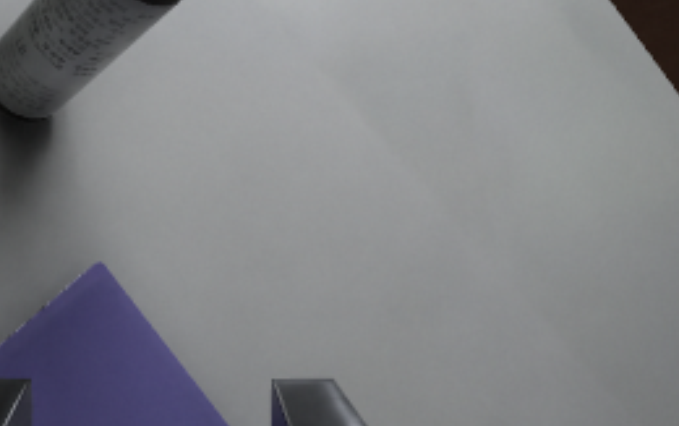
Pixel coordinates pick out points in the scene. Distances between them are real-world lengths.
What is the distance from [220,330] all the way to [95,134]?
58 millimetres

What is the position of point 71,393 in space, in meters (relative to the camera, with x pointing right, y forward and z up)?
(-0.058, 0.191, -0.039)

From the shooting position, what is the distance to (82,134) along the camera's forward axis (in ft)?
0.707

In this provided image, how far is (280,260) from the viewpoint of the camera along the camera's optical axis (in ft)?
0.815

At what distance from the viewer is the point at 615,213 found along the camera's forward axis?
1.224 feet

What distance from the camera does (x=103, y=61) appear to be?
18.2cm

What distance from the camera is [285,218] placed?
0.834ft

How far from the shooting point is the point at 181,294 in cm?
22.3

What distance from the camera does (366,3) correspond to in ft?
1.018

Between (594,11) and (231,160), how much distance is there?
0.236 meters

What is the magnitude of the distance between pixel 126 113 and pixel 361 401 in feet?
0.328

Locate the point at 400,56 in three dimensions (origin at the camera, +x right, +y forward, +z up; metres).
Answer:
(0.020, 0.314, 0.054)

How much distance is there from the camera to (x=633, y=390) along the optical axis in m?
0.342

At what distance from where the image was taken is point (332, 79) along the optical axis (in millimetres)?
286

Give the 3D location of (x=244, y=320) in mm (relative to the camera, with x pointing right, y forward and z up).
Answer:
(-25, 234, -27)
